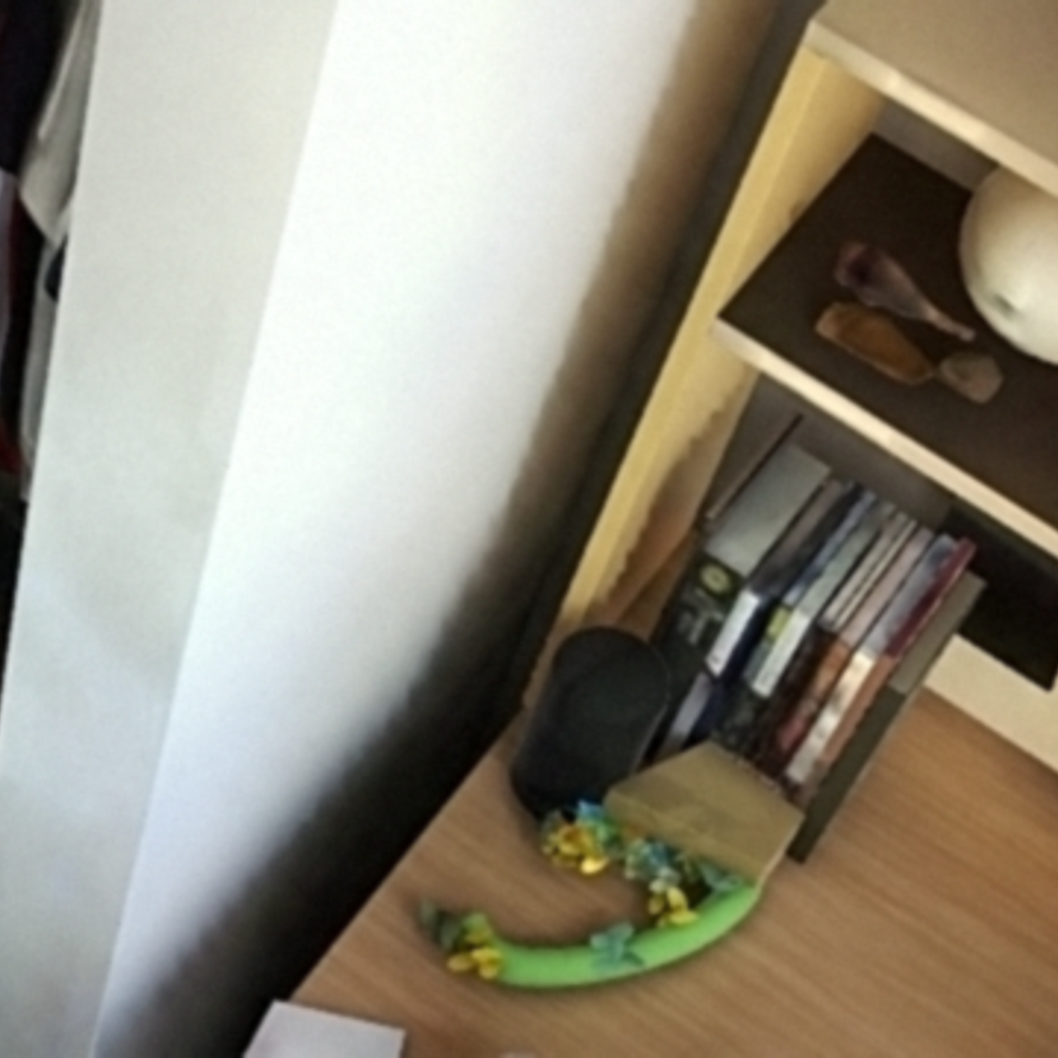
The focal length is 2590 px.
Prompt: Is the tan box at x=668, y=809's width under 4.9 centimetres?
Response: no

Prompt: Longest visible extent of the tan box at x=668, y=809? A rough figure will do. Don't use digits.
Response: thirteen centimetres

Prompt: How far does the tan box at x=668, y=809 sit from the black speaker at x=601, y=724? A rough figure will do. Don't use digits.
Response: eleven centimetres

